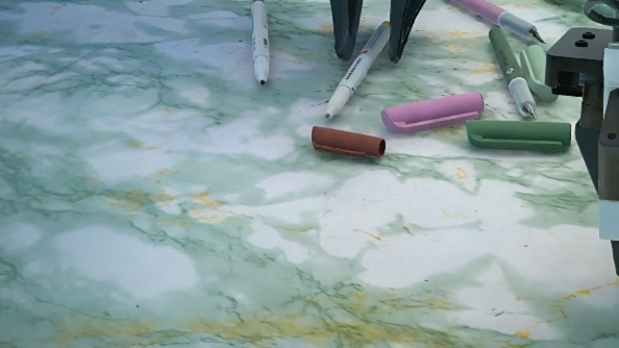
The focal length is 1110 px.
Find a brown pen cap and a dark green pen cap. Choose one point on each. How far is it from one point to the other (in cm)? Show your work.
Brown pen cap: at (347, 140), depth ≈ 59.7 cm
Dark green pen cap: at (514, 135), depth ≈ 60.1 cm
Offset in the image plane ≈ 9.0 cm
Depth offset = 60.1 - 59.7 = 0.4 cm
Straight-line distance = √(offset in the image plane² + depth offset²) = √(9.0² + 0.4²) = 9.0 cm
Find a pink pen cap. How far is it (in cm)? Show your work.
Location: (466, 105)
Edges: (383, 123), (483, 104)
Apparent size = √((483 - 383)² + (123 - 104)²) = 102 px
True size ≈ 5.8 cm
Depth = focal length · true size / apparent size = 1110 · 5.8 / 102 = 63.1 cm
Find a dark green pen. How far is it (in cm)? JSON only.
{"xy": [527, 101], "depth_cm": 63.0}
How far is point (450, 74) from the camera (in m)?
0.69
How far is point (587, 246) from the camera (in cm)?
52.4
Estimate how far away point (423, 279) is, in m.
0.51
